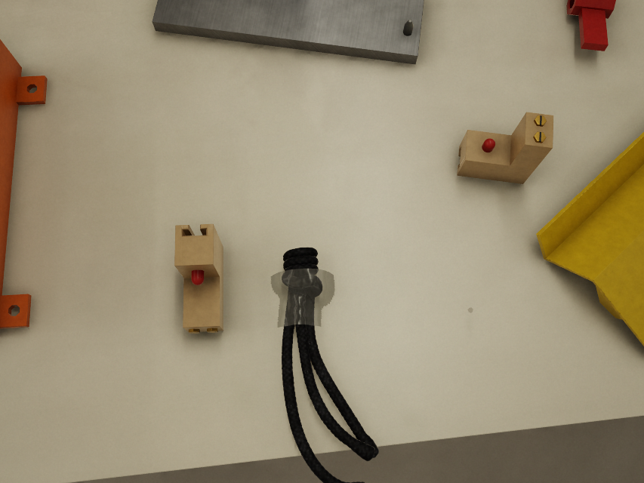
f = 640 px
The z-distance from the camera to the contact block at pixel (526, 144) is 41.3 centimeters.
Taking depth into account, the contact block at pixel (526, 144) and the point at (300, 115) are 16.7 centimeters apart.
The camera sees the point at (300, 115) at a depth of 48.4 centimeters.
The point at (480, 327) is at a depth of 43.7 centimeters.
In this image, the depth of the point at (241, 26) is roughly 49.2 centimeters.
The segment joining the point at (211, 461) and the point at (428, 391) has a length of 14.7 centimeters.
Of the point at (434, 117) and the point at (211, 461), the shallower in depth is the point at (211, 461).
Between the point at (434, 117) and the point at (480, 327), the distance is 16.2 centimeters.
